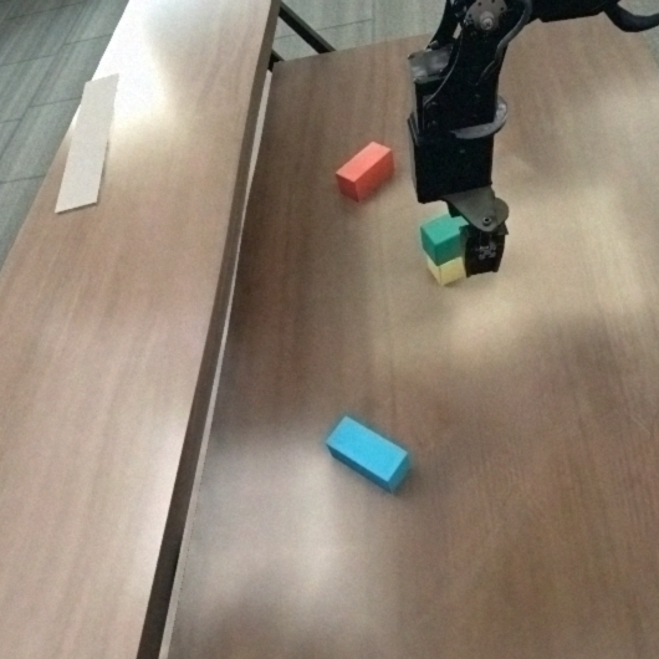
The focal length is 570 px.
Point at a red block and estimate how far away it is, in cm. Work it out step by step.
Pixel: (367, 179)
Edge pixels: (340, 192), (391, 149)
Size in the image = sqrt((391 - 340)^2 + (192 - 149)^2) = 67 px
Actual size ≈ 7.1 cm
Depth = focal length * actual size / size in the image = 570 * 7.1 / 67 = 60.4 cm
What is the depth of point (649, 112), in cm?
60.3
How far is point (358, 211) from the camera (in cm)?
61.4
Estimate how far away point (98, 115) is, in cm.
58.2
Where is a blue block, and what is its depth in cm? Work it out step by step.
Pixel: (374, 464)
Edge pixels: (333, 431), (404, 476)
Size in the image = sqrt((404 - 333)^2 + (476 - 431)^2) = 84 px
Actual size ≈ 6.4 cm
Depth = focal length * actual size / size in the image = 570 * 6.4 / 84 = 43.4 cm
